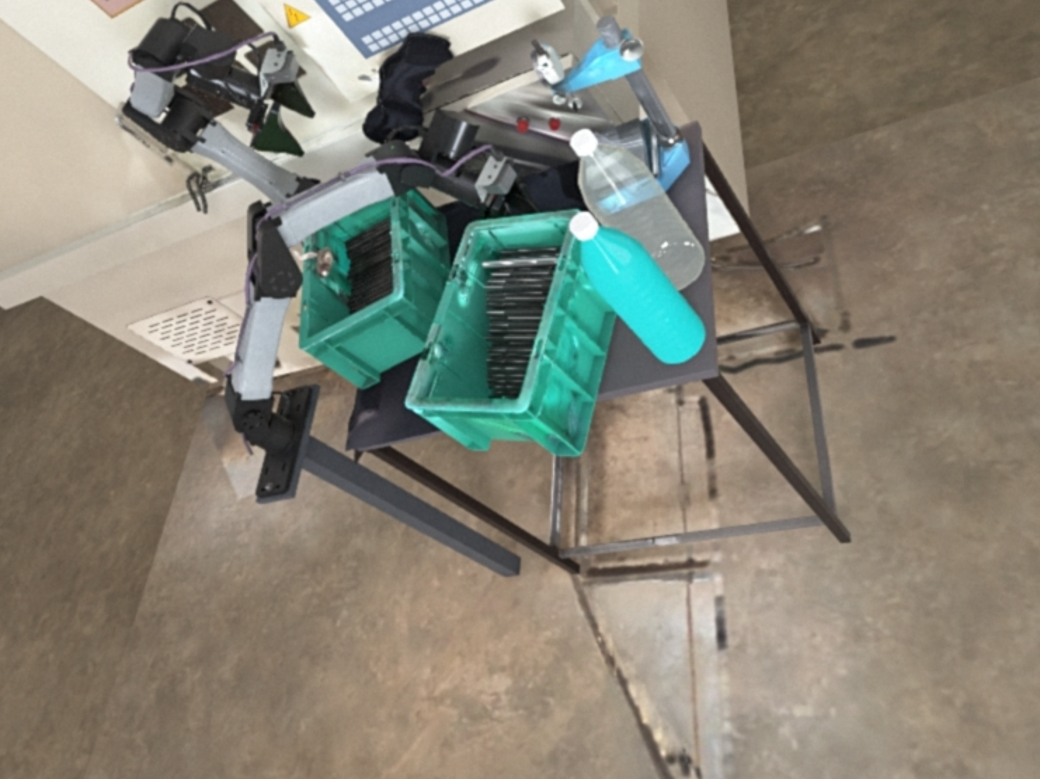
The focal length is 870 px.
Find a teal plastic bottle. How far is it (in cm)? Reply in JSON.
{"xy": [636, 291], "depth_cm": 106.0}
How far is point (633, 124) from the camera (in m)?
1.411
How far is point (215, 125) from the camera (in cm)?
158.9
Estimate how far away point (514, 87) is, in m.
1.410
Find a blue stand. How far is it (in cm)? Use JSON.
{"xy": [597, 63], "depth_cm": 123.4}
